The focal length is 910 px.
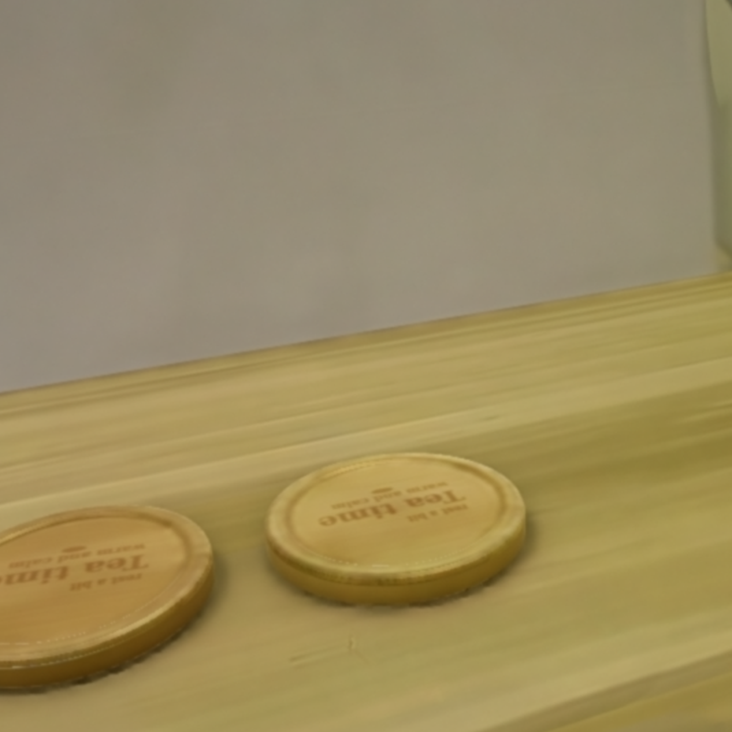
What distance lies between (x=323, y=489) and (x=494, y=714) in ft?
0.344

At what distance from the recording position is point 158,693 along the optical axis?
0.687 feet

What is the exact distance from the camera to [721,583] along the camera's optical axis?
23.0 cm

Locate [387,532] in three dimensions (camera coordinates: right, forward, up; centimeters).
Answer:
(0.6, 25.2, -4.7)

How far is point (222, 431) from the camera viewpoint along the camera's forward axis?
353mm

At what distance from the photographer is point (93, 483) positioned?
0.318 meters

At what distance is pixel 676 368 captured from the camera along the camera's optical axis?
378 mm

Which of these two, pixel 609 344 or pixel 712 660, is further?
pixel 609 344

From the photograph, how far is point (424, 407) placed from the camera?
0.360 m

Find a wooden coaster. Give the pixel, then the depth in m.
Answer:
(51,609), 0.231 m

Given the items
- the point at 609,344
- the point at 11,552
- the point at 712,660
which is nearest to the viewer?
the point at 712,660

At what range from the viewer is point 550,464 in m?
0.304

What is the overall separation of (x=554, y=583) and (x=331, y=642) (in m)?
0.062

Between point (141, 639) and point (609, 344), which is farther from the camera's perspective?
point (609, 344)

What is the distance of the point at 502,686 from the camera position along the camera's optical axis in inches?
7.89

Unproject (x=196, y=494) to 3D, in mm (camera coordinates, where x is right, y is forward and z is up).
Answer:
(-56, 304, -43)

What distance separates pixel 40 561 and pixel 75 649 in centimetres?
4.7

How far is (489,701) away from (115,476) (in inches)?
6.84
